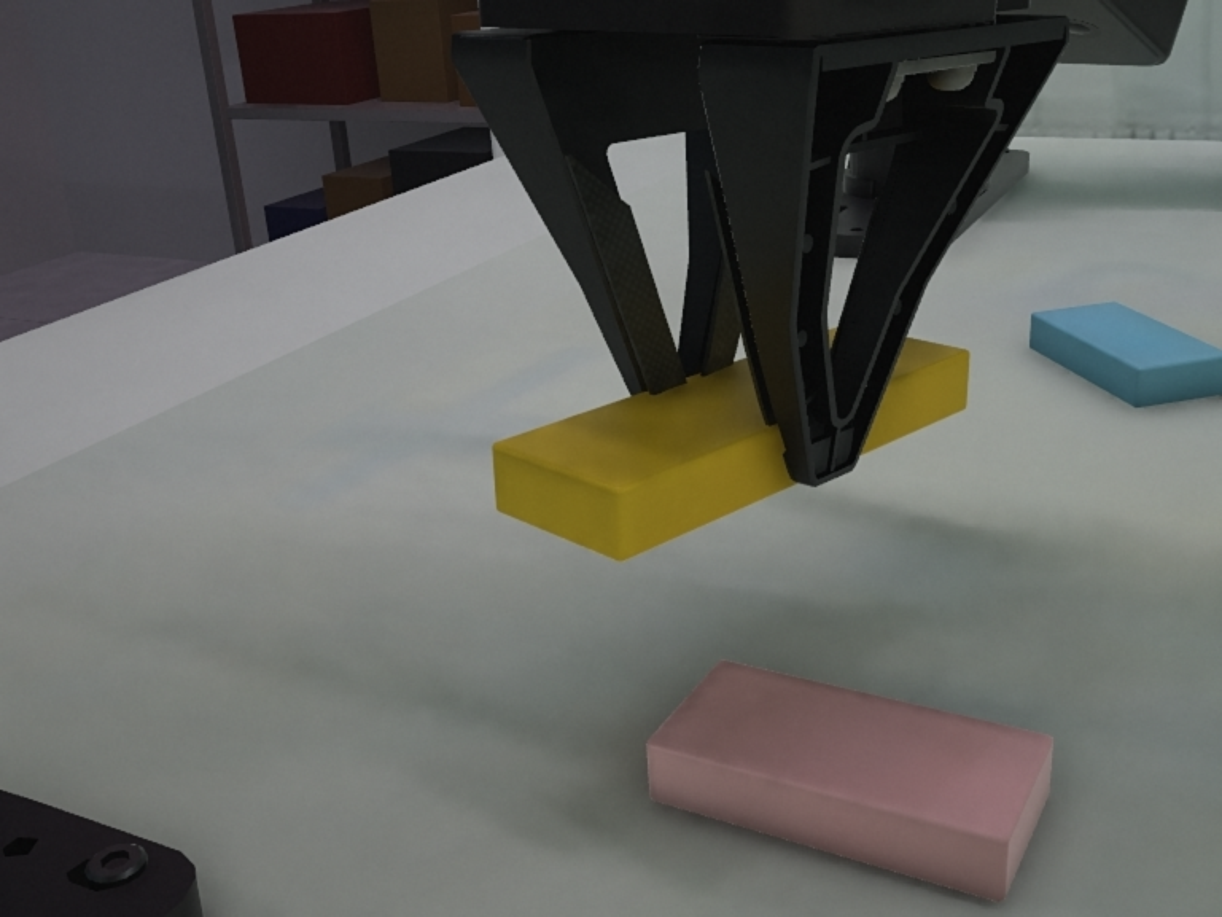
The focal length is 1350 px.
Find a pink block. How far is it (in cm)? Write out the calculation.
Position in the image: (828, 792)
Edges: (671, 714), (1037, 822)
Apparent size = √((1037 - 671)² + (822 - 714)²) = 382 px
True size ≈ 6.4 cm
Distance = focal length · true size / apparent size = 1350 · 6.4 / 382 = 22.6 cm
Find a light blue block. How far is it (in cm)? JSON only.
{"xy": [1119, 354], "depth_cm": 40.4}
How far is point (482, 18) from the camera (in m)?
0.219
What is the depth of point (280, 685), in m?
0.284
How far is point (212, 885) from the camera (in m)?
0.226
